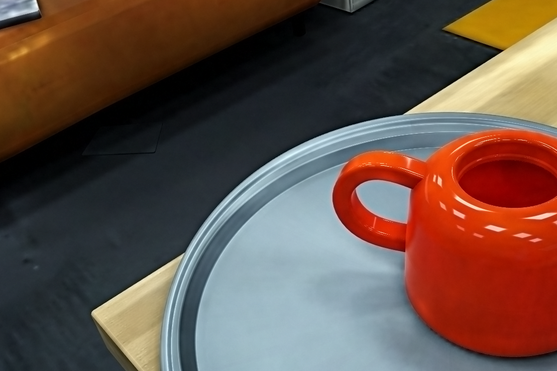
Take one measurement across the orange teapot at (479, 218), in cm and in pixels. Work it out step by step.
True span ≈ 11.5 cm
Opposite edges: (465, 136), (504, 356)
Span in pixels = √((504 - 465)² + (356 - 136)²) = 223 px
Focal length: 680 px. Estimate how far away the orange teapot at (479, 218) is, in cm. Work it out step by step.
Depth = focal length · true span / span in pixels = 680 · 11.5 / 223 = 35.1 cm
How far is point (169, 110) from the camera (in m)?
2.038
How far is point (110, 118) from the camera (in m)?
2.046
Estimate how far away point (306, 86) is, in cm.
204.4
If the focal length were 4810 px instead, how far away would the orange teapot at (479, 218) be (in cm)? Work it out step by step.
Depth = focal length · true span / span in pixels = 4810 · 11.5 / 223 = 248.0 cm
